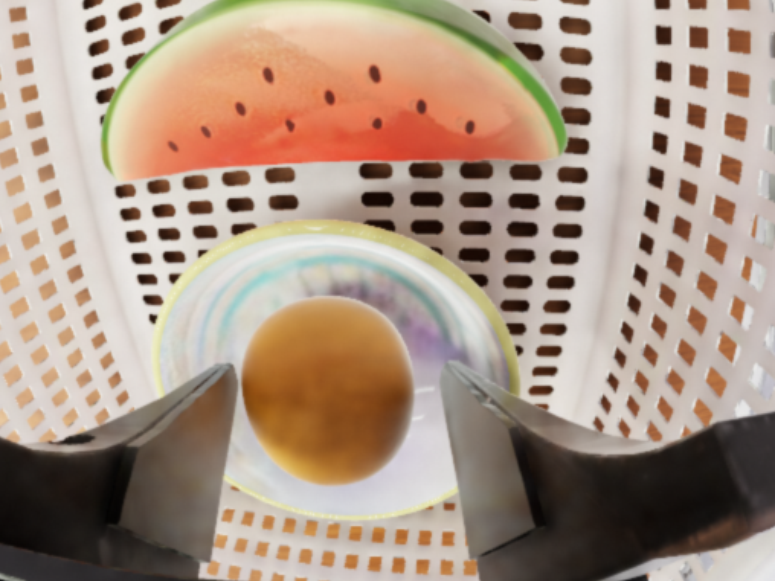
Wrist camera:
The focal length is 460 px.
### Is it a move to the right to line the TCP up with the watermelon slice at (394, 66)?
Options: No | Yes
Yes

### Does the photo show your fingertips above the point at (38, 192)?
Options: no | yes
no

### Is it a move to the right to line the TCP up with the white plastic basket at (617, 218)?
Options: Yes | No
Yes

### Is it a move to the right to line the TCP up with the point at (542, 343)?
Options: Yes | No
Yes

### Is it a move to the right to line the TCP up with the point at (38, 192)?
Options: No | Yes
No

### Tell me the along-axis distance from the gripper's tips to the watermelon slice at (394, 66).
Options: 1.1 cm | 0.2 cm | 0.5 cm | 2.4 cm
2.4 cm

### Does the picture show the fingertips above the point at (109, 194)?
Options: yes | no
no

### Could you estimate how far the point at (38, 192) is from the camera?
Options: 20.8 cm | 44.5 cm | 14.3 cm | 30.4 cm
14.3 cm

